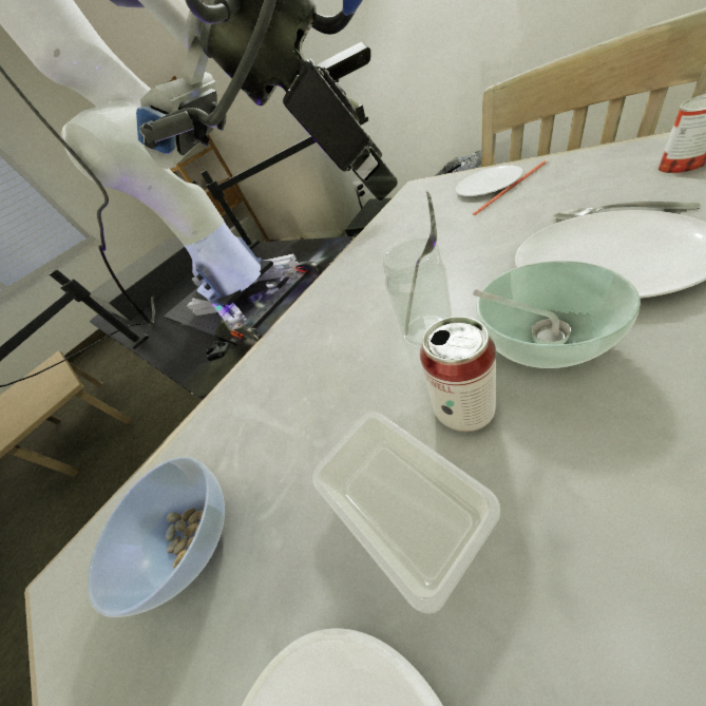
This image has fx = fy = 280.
Input: Who's farther from the camera here, the clear plastic food container at 435,533 or the white plate at 499,179?
A. the white plate B. the clear plastic food container
Output: A. the white plate
Input: Estimate the distance between the camera and the blue bowl at 120,551.
A. 30.8 cm B. 8.8 cm C. 13.4 cm D. 20.3 cm
Output: A. 30.8 cm
Input: Which is closest to the camera between the spot at pixel 517,39 and the chair at 636,59?
A. the spot at pixel 517,39 B. the chair at 636,59
Output: B. the chair at 636,59
Input: Depth estimate for the spot at pixel 656,377, please.
A. 29.6 cm B. 14.9 cm C. 41.8 cm D. 21.0 cm
Output: A. 29.6 cm
Input: How far off is the spot at pixel 675,271 from whoever took this picture?
A. 18.0 cm B. 36.4 cm C. 25.6 cm D. 51.7 cm
Output: B. 36.4 cm
Input: how far away is the spot at pixel 431,695 from the camera in this shot
A. 9.4 cm B. 15.3 cm
Output: B. 15.3 cm
